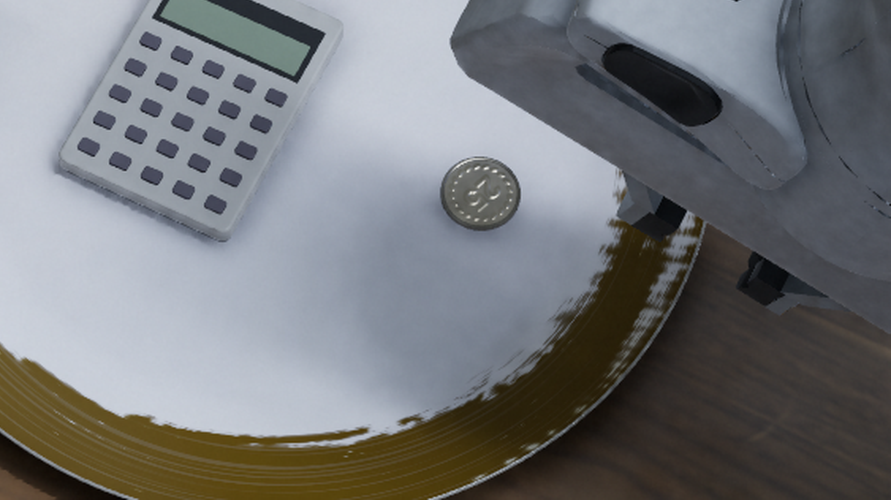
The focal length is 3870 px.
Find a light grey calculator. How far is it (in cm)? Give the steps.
Position in the image: (193, 135)
Endpoints: (119, 49), (284, 141)
Size in pixels = √((284 - 119)² + (141 - 49)²) = 189 px
Actual size ≈ 5.9 cm
Distance from the camera = focal length × actual size / size in pixels = 3870 × 5.9 / 189 = 120.8 cm
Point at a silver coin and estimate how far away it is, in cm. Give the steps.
Position in the image: (478, 196)
Endpoints: (440, 193), (520, 193)
Size in pixels = 520 - 440 = 80 px
Actual size ≈ 2.4 cm
Distance from the camera = focal length × actual size / size in pixels = 3870 × 2.4 / 80 = 116.1 cm
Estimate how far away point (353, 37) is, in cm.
119.0
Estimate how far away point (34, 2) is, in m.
1.195
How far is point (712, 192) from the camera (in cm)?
103.2
